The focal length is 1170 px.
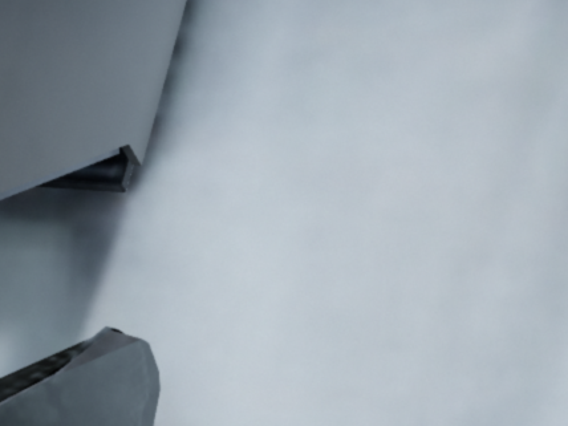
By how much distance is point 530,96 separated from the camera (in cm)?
36.6

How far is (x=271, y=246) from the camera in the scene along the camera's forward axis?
35.8cm

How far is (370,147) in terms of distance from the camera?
1.207 feet

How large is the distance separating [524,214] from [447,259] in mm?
27

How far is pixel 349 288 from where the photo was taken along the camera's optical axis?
34.6 cm

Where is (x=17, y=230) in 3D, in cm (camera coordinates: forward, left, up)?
(37.8, 8.1, -0.6)

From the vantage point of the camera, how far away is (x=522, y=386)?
320 millimetres

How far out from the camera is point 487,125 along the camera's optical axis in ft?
1.19

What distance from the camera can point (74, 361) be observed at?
133 millimetres

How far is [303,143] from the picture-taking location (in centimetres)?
37.3

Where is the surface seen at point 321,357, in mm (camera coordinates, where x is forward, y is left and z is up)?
(337, -11, -41)

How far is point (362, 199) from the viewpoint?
0.36 metres

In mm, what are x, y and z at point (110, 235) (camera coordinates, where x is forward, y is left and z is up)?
(370, 52, -7)

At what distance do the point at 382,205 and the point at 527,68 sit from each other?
0.07 m
